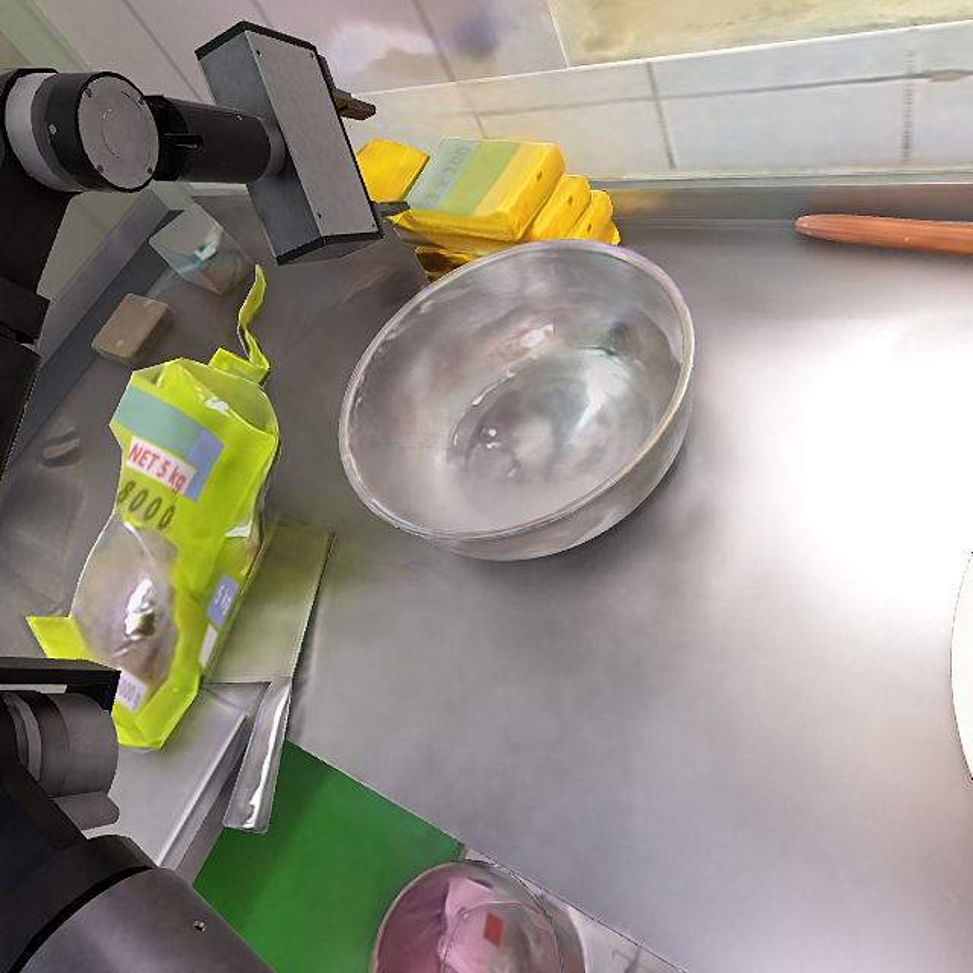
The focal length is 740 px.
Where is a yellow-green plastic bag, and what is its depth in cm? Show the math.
Pixel: (148, 561)
Opposite edges: (120, 475), (264, 537)
Span in pixels = √((264 − 120)² + (537 − 475)²) = 157 px
Actual span ≈ 13.7 cm
Depth = focal length × actual span ÷ span in pixels = 740 × 13.7 ÷ 157 = 64.6 cm
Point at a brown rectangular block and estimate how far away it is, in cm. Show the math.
Pixel: (134, 316)
Opposite edges: (111, 358), (154, 299)
Span in pixels = √((154 − 111)² + (358 − 299)²) = 73 px
Actual span ≈ 10.2 cm
Depth = focal length × actual span ÷ span in pixels = 740 × 10.2 ÷ 73 = 103.4 cm
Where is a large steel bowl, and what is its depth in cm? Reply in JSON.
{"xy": [548, 358], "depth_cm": 71.1}
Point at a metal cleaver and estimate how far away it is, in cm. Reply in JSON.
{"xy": [274, 586], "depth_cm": 69.8}
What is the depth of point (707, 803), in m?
0.463
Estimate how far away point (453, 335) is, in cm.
71.2
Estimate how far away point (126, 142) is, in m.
0.379
